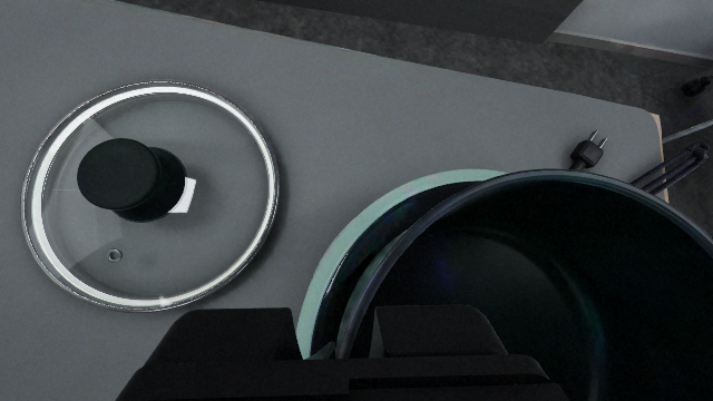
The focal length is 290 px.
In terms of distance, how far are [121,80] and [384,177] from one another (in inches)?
10.39

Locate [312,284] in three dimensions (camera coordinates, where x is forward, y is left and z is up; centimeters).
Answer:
(19.0, 2.9, -5.6)

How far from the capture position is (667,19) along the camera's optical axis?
3.769 feet

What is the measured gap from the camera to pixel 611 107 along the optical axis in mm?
326

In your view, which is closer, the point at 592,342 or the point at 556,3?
the point at 592,342

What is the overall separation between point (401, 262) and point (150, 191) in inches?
6.93

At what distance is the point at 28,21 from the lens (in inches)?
10.53

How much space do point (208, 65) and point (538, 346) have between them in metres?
0.365

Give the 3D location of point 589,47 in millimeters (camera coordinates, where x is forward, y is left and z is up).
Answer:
(1310, -1071, 703)

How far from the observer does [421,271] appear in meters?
0.193

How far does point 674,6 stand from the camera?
1.090 metres

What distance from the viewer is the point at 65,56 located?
266 mm

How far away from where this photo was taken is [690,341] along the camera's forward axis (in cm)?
14.8

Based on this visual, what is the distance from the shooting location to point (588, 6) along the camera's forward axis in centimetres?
111.5

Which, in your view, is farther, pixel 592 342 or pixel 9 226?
pixel 9 226

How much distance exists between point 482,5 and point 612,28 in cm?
60.1

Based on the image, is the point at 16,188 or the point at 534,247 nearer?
the point at 534,247

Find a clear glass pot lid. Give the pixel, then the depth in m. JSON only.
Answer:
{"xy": [182, 194], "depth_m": 0.223}
